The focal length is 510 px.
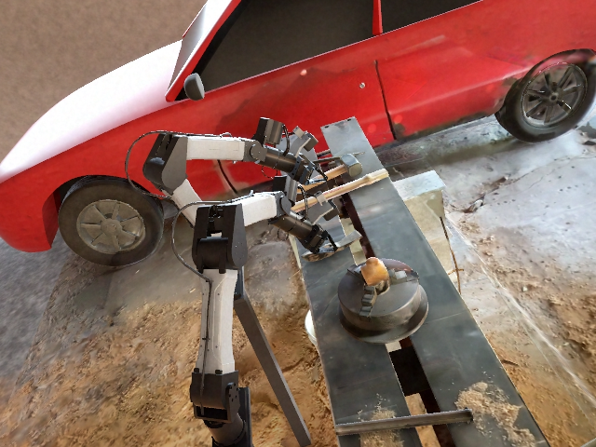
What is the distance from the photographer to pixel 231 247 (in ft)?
3.155

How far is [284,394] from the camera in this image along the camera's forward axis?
5.577 ft

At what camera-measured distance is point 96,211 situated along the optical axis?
115.15 inches

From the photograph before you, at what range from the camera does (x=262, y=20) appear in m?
2.533

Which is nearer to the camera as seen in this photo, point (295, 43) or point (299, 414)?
point (299, 414)

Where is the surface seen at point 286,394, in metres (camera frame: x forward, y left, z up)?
(1.701, 0.039, -0.570)

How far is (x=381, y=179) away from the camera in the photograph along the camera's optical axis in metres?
1.633

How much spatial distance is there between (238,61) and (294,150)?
4.386 ft

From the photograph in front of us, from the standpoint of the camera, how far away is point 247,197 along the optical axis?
1104 millimetres

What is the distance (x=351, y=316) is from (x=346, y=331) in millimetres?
57

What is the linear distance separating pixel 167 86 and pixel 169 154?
183.8 centimetres

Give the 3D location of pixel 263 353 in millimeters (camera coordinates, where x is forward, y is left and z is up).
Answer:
(1584, 108, -404)

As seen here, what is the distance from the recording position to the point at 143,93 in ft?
9.447

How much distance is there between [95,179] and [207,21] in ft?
3.542

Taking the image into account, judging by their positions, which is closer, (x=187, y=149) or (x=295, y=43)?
(x=187, y=149)

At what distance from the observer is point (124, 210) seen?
300.4 cm
